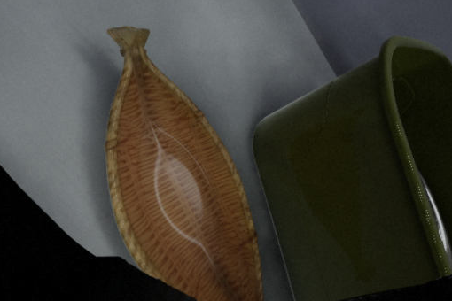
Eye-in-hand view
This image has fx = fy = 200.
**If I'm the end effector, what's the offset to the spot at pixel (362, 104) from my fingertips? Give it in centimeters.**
Roughly 7.7 cm to the right, 7.2 cm up and 6.6 cm forward.

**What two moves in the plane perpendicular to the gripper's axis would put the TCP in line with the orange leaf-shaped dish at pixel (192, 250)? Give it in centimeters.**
The sideways and vertical offset from the gripper's axis to the orange leaf-shaped dish at pixel (192, 250) is 4.9 cm to the left and 5.7 cm down.

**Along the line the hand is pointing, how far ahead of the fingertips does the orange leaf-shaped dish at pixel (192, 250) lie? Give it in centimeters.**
Estimated 12.4 cm.

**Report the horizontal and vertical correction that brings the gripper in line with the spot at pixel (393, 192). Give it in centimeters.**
Go 8.8 cm to the right and 1.6 cm up.

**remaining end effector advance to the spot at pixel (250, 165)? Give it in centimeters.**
Estimated 18.9 cm.

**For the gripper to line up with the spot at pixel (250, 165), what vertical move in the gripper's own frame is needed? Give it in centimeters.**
Should be 1.1 cm up.

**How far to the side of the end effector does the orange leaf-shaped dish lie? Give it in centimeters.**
4.9 cm to the left, roughly.

